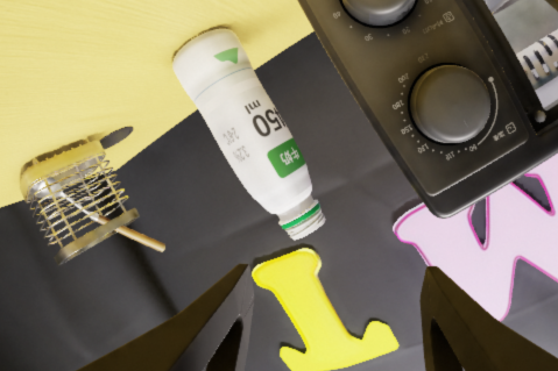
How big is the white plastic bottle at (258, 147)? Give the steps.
Actual span ≈ 19.3 cm
Edge pixels: (196, 37), (308, 234)
Apparent span = √((308 - 196)² + (234 - 37)²) = 227 px
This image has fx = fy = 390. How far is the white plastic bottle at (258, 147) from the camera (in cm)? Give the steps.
Depth = focal length · actual span / apparent span = 390 · 19.3 / 227 = 33.2 cm
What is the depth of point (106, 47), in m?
0.234
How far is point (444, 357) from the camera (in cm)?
8.5
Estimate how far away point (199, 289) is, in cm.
84.9
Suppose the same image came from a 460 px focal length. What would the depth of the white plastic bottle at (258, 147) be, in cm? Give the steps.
Depth = focal length · actual span / apparent span = 460 · 19.3 / 227 = 39.1 cm
